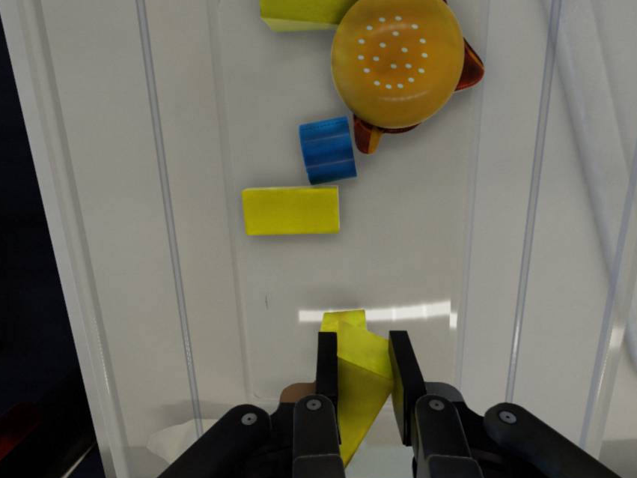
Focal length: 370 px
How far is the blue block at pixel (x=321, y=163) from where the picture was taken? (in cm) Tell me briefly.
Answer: I'd say 22 centimetres.
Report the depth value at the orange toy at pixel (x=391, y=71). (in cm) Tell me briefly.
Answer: 19 centimetres.
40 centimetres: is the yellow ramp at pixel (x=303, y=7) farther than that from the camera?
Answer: no
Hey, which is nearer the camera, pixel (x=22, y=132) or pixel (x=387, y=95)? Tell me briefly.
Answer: Pixel (x=387, y=95) is closer.
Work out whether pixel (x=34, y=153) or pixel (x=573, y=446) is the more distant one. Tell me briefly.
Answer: It would be pixel (x=34, y=153).
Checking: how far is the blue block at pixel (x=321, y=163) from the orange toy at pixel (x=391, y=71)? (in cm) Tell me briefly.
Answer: approx 6 centimetres
